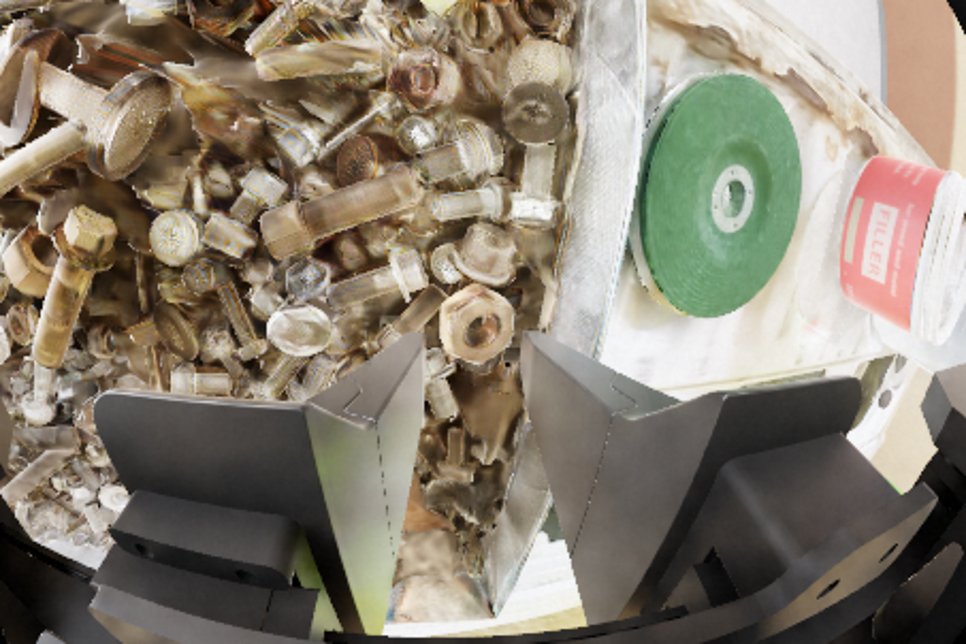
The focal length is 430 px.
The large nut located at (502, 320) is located 1.2 cm from the end effector's fingertips.
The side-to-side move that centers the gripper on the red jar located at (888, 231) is 23.2 cm to the right.
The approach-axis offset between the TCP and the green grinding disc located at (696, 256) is 3.7 cm.
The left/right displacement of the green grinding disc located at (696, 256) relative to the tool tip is 8.6 cm to the right.
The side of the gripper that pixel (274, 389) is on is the left.
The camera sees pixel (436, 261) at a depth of 11.7 cm.
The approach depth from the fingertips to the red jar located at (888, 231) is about 4.4 cm.
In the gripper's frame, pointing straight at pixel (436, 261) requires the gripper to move up.
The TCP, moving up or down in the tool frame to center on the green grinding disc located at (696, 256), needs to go 1.7 cm up.
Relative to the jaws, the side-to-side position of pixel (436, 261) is 1.0 cm to the left.
